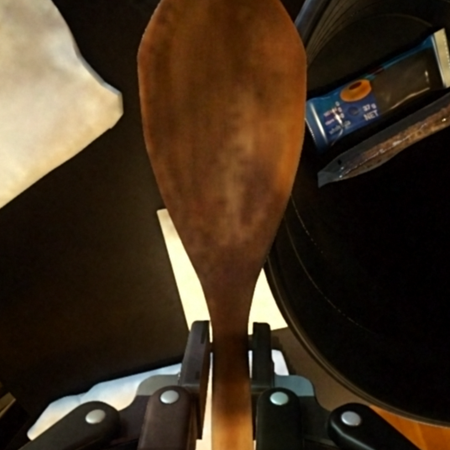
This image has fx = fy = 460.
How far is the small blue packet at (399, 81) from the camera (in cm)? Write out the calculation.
Physical size ≈ 13.9 cm
Opposite edges: (308, 129), (449, 55)
Size in pixels = √((449 - 308)² + (129 - 55)²) = 159 px
Distance = focal length · physical size / size in pixels = 460 · 13.9 / 159 = 40.2 cm
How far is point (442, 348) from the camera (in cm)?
29.8
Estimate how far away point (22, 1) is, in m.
0.370
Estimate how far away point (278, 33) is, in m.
0.120
